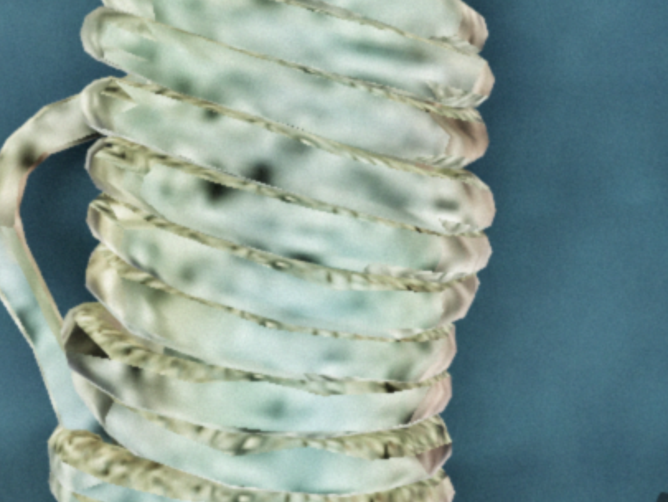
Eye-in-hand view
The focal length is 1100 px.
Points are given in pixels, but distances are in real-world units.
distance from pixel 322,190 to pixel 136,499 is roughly 0.04 metres
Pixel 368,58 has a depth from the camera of 0.12 metres.
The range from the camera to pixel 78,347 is 0.13 metres.
